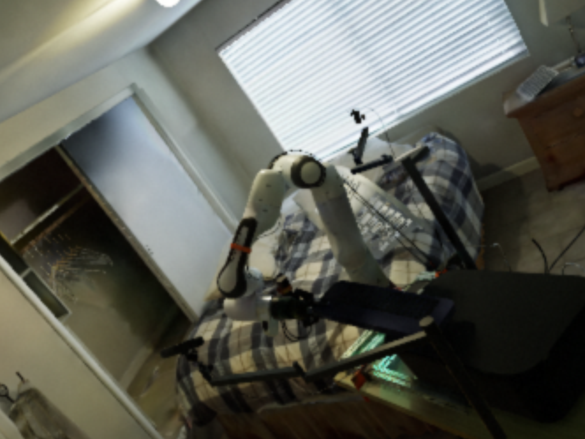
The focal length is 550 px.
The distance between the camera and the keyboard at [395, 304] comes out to 158 cm.
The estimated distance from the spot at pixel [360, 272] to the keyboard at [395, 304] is 36 cm.
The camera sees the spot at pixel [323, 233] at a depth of 330 cm.
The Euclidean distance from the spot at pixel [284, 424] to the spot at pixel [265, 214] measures 154 cm.
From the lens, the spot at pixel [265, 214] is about 172 cm away.
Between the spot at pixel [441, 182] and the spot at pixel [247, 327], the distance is 134 cm.
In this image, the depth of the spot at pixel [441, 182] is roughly 316 cm.
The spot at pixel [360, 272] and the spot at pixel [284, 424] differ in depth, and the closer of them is the spot at pixel [360, 272].
